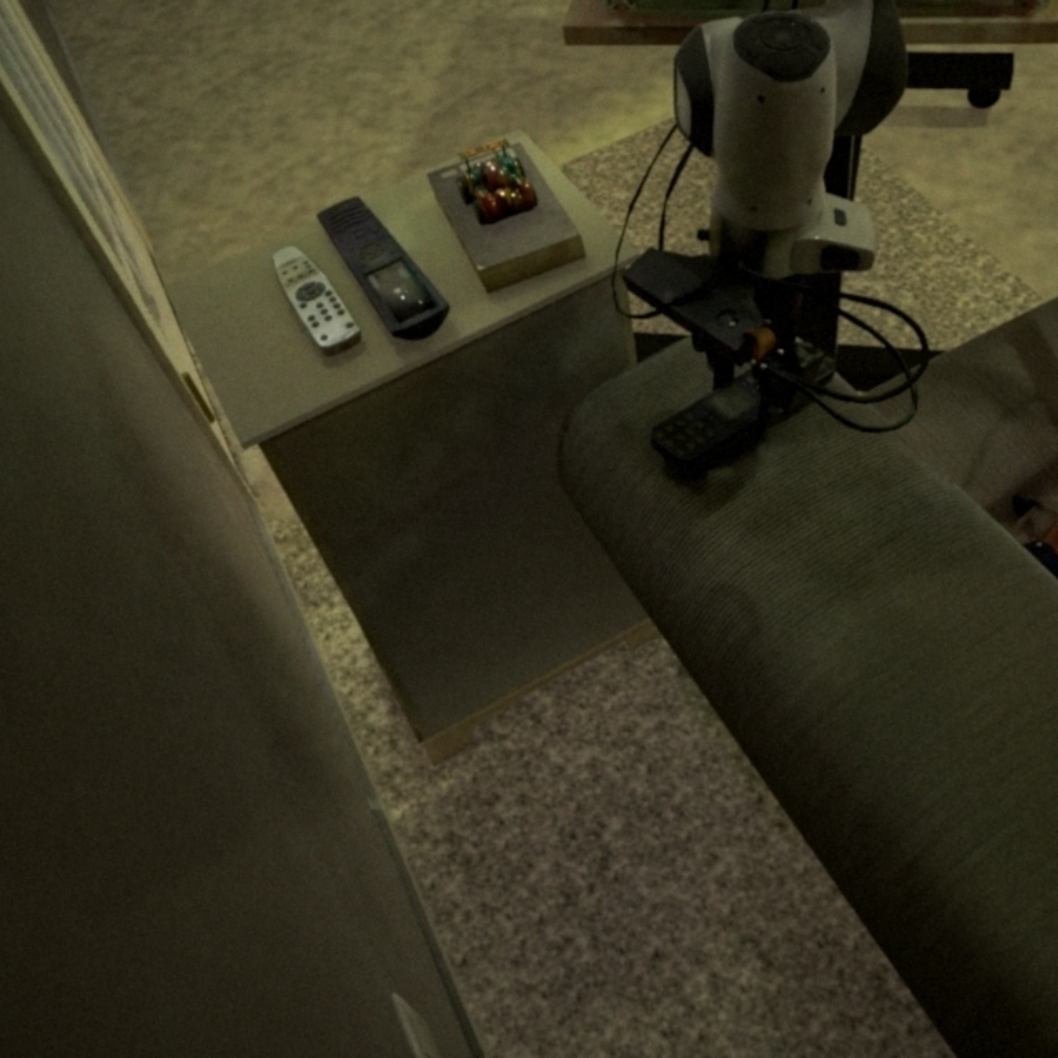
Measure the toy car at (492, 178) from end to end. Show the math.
Real size ≈ 7.8 cm
Edge pixels: (481, 146), (506, 218)
Size in the image = √((506 - 481)² + (218 - 146)²) = 76 px
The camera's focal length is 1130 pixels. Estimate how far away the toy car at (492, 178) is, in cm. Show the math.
Depth = focal length · real size / size in the image = 1130 · 7.8 / 76 = 116.0 cm
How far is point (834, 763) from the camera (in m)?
0.854
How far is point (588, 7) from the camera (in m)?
1.410
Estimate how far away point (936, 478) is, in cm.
99.8
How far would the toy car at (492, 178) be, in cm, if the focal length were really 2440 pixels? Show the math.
Depth = focal length · real size / size in the image = 2440 · 7.8 / 76 = 250.4 cm
